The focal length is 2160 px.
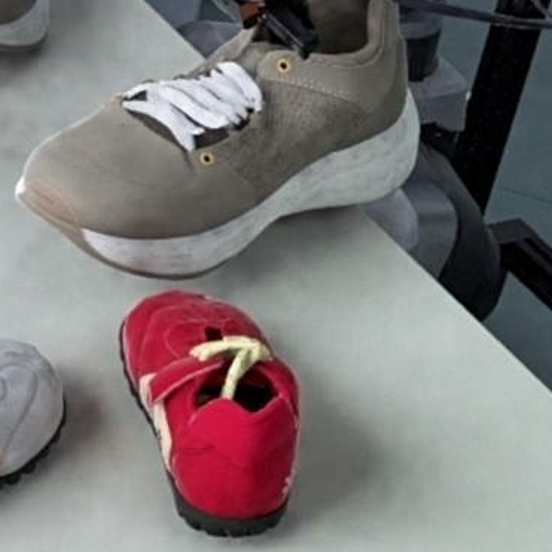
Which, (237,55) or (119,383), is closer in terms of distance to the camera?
(119,383)

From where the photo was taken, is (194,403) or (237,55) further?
(237,55)

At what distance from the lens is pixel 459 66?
3.129m

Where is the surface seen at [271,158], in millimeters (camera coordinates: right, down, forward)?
(-2, -63, 1151)

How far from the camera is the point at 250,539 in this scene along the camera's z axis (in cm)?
101.4

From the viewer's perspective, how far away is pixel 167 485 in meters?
1.033

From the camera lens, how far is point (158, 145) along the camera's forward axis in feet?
3.653

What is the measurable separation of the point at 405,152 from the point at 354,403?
194mm

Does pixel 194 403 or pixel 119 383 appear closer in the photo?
pixel 194 403

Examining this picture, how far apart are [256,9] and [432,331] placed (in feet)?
0.657

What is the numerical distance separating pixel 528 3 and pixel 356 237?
1.090m

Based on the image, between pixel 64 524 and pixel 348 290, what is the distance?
0.269m

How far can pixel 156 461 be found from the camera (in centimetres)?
104.6

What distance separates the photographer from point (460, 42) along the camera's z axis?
3192mm

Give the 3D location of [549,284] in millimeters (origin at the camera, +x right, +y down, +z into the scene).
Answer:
(315, 10, 2475)

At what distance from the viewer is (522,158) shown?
2.947 m

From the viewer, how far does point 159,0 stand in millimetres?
2986
